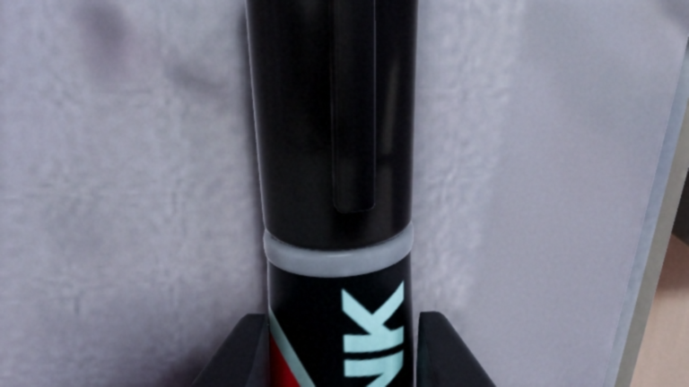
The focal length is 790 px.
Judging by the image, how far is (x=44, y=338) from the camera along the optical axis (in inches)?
4.72

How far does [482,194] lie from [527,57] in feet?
0.08

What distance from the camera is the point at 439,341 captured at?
0.10 m

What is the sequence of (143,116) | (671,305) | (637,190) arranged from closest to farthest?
(143,116), (637,190), (671,305)

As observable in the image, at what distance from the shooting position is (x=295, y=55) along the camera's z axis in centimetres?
8.6

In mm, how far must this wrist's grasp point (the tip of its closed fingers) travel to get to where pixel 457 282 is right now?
31

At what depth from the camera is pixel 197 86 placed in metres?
0.11

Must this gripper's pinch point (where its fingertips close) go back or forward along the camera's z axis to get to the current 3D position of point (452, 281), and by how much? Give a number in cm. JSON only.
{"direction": "forward", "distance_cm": 2.3}

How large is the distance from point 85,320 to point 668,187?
0.334 feet

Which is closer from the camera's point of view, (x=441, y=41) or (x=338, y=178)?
(x=338, y=178)

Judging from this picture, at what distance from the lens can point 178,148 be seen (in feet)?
0.37

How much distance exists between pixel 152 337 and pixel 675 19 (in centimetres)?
9.7

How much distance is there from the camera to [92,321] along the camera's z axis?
0.12 metres

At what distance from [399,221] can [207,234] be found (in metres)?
0.03

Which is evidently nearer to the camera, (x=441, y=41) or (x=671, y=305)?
(x=441, y=41)

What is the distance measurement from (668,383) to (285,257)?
22.4 cm

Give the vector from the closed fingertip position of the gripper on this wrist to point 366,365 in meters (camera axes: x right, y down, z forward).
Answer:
(0.003, 0.001, -0.007)

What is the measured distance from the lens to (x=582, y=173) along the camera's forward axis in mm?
133

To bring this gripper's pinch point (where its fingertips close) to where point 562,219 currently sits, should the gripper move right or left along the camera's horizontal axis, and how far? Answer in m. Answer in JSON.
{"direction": "right", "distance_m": 0.037}

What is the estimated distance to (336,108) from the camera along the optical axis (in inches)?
3.42

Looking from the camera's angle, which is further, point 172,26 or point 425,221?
point 425,221

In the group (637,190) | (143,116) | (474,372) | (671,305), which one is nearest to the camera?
(474,372)

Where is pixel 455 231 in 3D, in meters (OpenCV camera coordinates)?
(0.018, 0.006, 0.131)

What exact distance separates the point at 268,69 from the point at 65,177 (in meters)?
0.04

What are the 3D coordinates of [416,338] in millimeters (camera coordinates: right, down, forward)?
(13, 25, 138)

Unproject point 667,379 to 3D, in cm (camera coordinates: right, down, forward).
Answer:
(11.3, 6.5, 27.7)

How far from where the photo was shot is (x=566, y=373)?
0.15m
